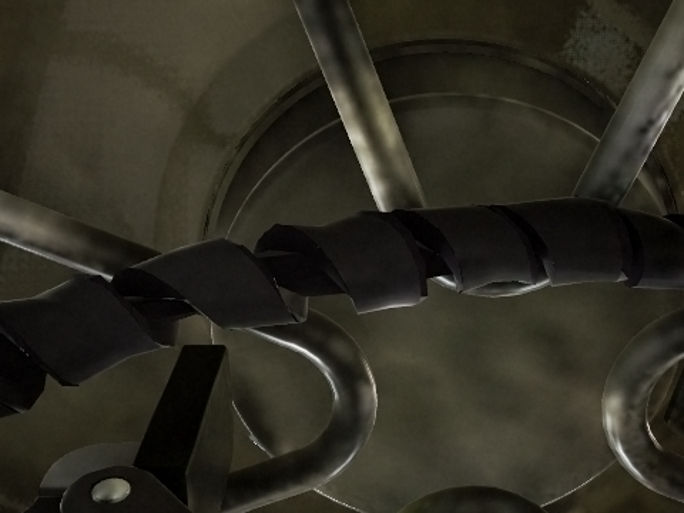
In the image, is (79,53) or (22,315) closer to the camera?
(22,315)

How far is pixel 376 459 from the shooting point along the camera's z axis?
0.187m

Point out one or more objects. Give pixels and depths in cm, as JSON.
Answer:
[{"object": "grate", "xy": [663, 346], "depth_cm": 14.7}]

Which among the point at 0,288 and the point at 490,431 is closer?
the point at 490,431

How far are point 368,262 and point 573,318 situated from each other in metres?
0.074

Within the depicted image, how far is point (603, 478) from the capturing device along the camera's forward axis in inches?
8.78

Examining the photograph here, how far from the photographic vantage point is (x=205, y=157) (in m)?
0.193

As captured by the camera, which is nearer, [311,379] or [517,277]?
[517,277]

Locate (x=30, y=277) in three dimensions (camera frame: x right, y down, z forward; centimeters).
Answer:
(-6.7, 0.4, 21.2)

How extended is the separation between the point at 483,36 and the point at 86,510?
111 millimetres

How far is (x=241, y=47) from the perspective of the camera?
0.618 ft

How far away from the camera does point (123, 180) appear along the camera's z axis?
0.202 metres

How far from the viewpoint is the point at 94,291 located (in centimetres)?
10.3

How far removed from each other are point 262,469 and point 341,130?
5.8 centimetres

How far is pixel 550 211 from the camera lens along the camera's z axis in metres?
0.123

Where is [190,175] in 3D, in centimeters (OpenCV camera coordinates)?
(-3.0, -1.6, 19.5)

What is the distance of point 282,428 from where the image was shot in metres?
0.186

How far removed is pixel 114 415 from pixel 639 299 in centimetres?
12.0
